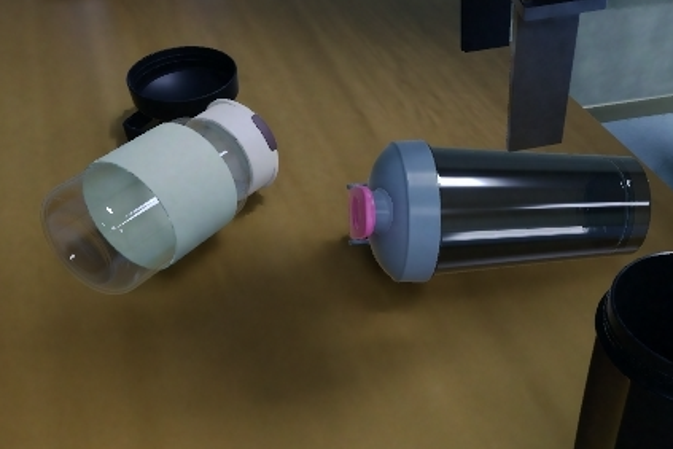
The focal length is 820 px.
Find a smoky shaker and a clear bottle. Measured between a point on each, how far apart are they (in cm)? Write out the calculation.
Smoky shaker: pixel (490, 191), depth ≈ 52.0 cm
Clear bottle: pixel (182, 175), depth ≈ 52.4 cm
Difference across the image ≈ 19.7 cm
Depth difference = 52.4 − 52.0 = 0.4 cm
Straight-line distance = √(difference across the image² + depth difference²) = √(19.7² + 0.4²) = 19.7 cm
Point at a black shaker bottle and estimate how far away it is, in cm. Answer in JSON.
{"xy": [641, 421], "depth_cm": 33.4}
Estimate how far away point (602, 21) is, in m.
1.80
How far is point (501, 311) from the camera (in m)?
0.55
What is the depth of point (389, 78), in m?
0.80
